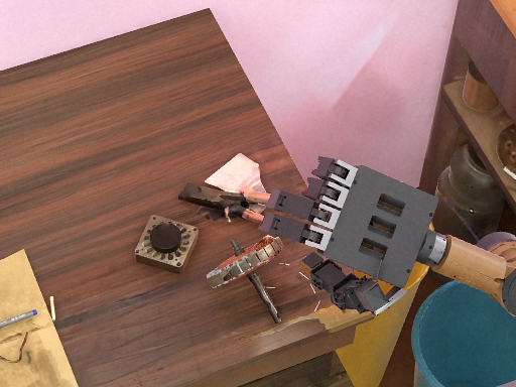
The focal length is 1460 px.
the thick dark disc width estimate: 5 centimeters
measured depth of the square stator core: 214 centimeters
